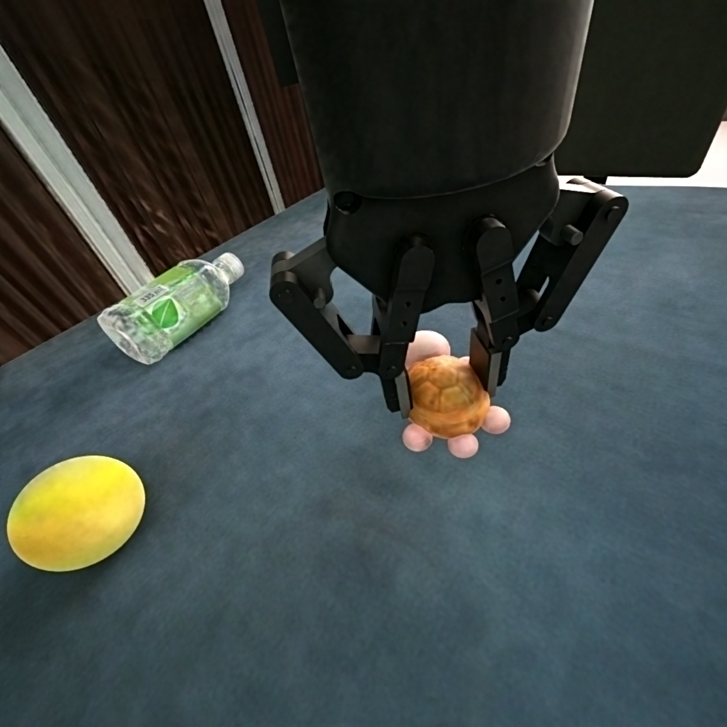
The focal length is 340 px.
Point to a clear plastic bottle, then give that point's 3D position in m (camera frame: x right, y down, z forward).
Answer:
(139,331), at (-0.214, -0.030, 0.326)

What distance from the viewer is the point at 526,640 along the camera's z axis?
0.153 meters

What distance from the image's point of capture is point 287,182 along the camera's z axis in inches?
37.05

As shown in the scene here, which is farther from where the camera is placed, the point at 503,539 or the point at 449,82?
the point at 503,539

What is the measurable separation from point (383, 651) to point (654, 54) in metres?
1.191

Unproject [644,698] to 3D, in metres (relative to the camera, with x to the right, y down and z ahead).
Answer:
(0.111, 0.132, 0.135)

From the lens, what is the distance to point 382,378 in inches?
6.69

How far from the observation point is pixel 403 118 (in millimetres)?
76

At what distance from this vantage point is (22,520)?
178 mm

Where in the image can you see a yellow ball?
(57, 532)

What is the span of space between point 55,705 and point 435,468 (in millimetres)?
227

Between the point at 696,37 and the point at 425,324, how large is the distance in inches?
38.28

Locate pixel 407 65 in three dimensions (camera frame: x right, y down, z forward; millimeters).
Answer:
(9, -60, 69)

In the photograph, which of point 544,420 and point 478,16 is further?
point 544,420

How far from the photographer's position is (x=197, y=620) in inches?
7.19

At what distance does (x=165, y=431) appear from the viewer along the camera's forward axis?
0.944 ft

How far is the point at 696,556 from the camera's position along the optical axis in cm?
16.4

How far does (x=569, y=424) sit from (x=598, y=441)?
0.018 metres

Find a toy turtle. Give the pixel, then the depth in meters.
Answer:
[450, 400], 0.175 meters
